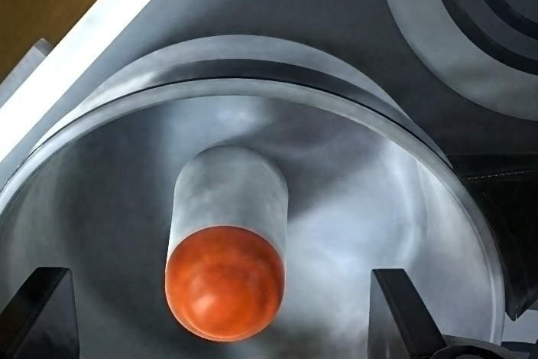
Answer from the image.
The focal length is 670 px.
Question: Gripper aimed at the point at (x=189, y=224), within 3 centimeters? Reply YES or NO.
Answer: YES

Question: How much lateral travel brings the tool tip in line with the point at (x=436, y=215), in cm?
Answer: 6 centimeters to the right

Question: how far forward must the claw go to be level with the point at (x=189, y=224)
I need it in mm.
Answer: 19 millimeters

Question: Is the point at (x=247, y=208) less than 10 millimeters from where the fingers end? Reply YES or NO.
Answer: NO

